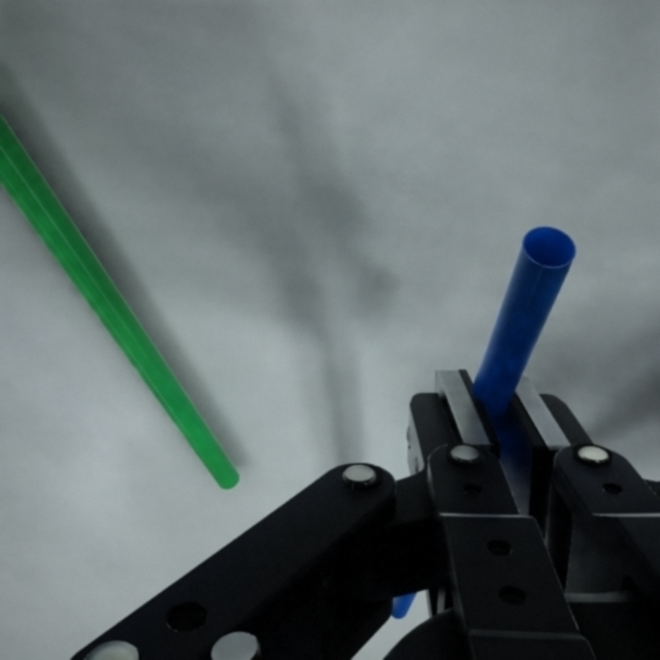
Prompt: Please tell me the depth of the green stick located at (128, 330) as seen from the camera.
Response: Roughly 7.6 inches from the viewpoint.

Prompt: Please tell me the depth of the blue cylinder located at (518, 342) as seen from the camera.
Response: About 5.0 inches from the camera.

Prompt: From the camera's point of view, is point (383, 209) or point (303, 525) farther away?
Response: Point (383, 209), by depth.

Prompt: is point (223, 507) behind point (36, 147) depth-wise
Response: Yes

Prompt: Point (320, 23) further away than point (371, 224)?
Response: No

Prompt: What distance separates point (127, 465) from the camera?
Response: Depth: 10.3 inches.

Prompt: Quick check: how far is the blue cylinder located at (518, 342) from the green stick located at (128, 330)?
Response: I'd say 4.2 inches.

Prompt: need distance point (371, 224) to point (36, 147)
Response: That's roughly 3.0 inches.

